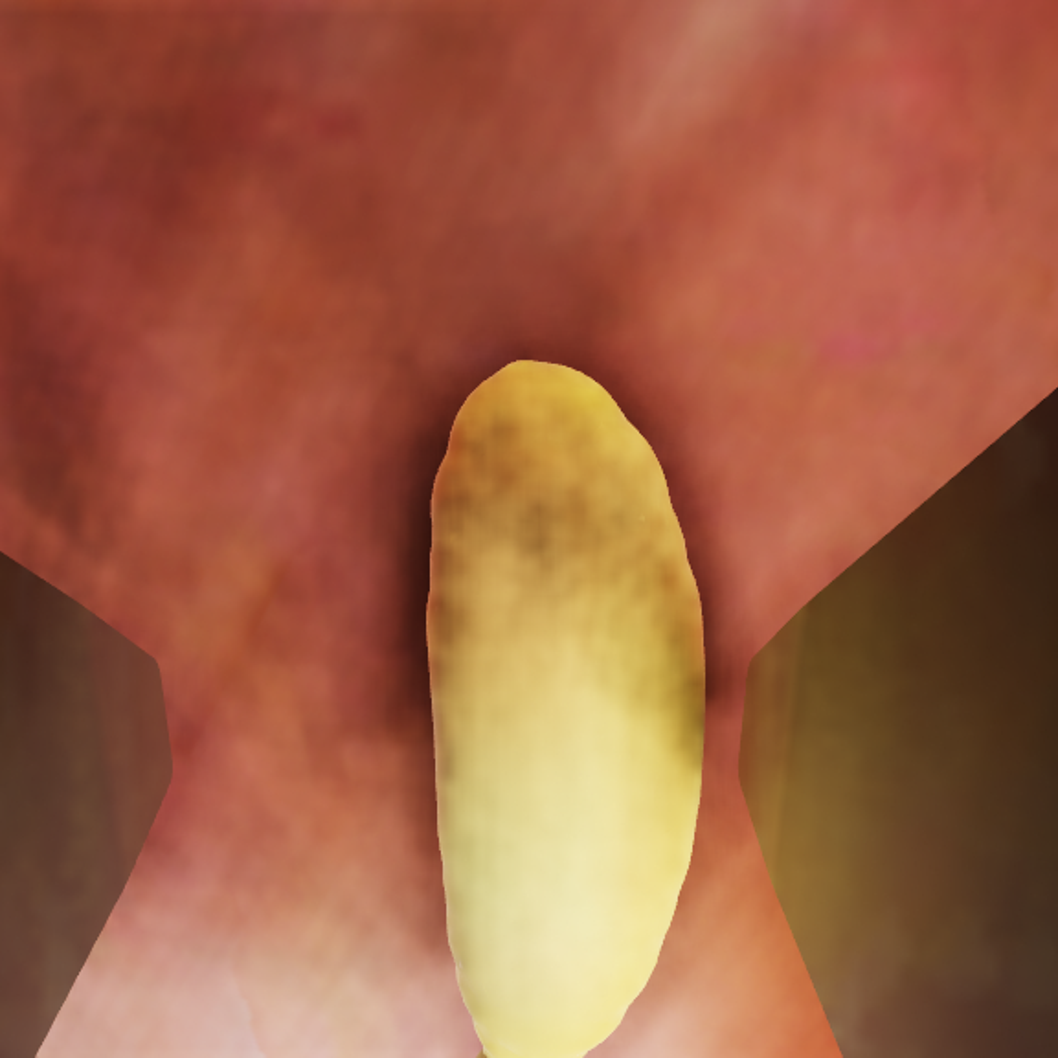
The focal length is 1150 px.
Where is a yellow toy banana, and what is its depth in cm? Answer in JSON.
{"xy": [531, 667], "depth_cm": 8.5}
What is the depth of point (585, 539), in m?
0.084
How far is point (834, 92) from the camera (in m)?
0.090
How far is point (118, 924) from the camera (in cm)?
12.8
